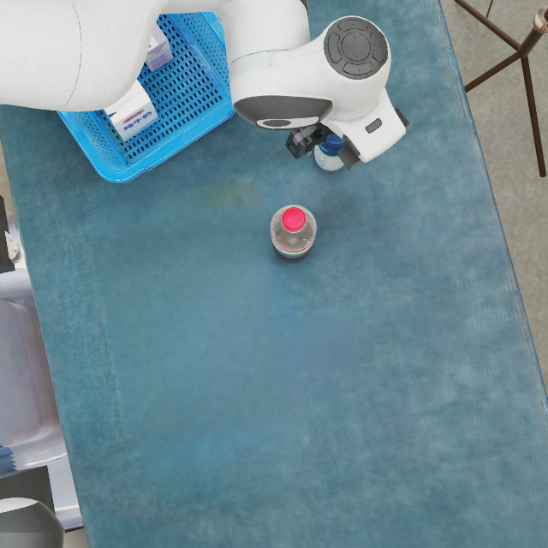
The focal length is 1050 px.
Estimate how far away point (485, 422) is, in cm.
155.8
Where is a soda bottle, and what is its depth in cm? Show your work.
Location: (288, 243)
Edge pixels: (270, 234), (314, 234)
Apparent span = 314 - 270 = 44 px
Actual span ~ 6.0 cm
Depth = focal length * actual span / apparent span = 1050 * 6.0 / 44 = 143.2 cm
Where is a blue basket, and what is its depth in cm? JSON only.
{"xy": [224, 110], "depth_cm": 150.6}
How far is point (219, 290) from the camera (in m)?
1.584
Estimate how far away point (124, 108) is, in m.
1.504
